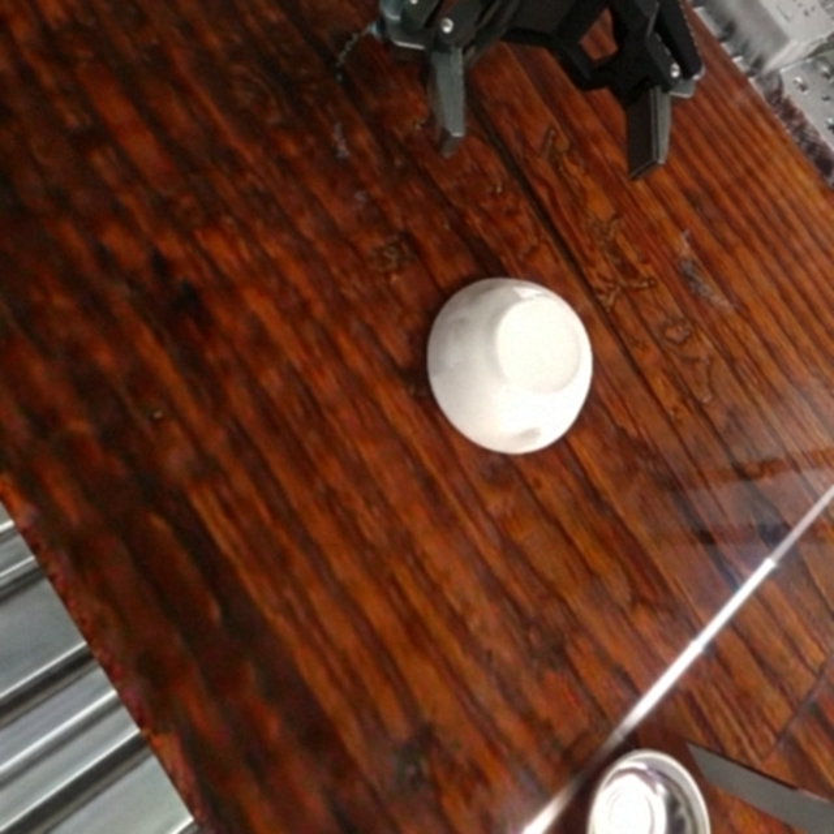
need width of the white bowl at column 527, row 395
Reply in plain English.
8.5 cm or so.
